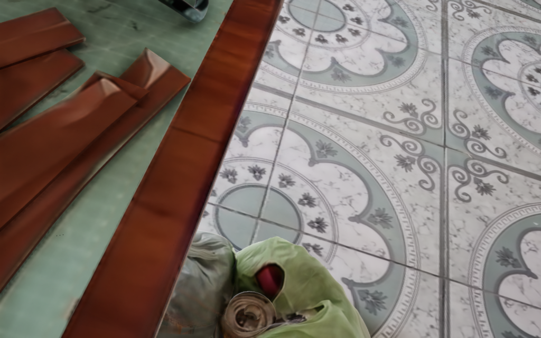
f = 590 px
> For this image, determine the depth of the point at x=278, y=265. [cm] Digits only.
111.2
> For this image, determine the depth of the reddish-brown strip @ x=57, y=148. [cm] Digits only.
33.6
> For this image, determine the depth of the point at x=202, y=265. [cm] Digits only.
109.6
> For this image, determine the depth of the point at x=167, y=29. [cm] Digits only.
44.0
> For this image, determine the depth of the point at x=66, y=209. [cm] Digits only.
31.9
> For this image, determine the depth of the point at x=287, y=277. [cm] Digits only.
110.6
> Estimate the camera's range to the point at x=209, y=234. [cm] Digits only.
119.5
